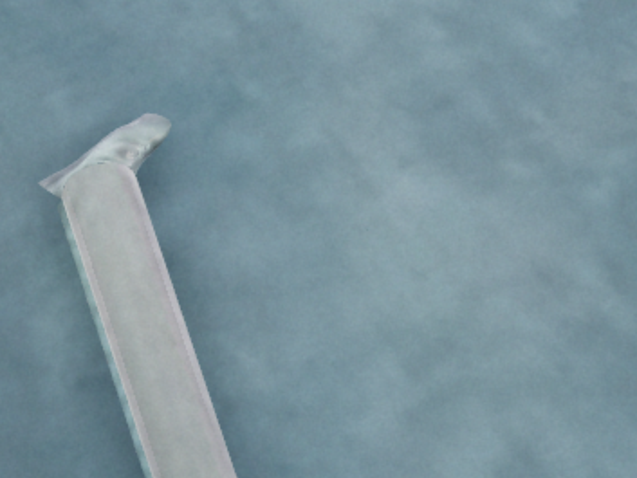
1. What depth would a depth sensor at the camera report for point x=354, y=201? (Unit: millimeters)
1018 mm
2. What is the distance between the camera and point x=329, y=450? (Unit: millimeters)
990 mm
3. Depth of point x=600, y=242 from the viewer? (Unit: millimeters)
1007 mm
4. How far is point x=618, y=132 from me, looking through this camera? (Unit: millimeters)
1019 mm
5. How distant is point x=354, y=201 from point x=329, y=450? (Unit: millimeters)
48 mm
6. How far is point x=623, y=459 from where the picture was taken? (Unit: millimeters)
982 mm
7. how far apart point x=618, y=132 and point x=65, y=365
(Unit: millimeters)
96 mm
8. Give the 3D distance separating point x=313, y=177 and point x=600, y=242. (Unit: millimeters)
49 mm
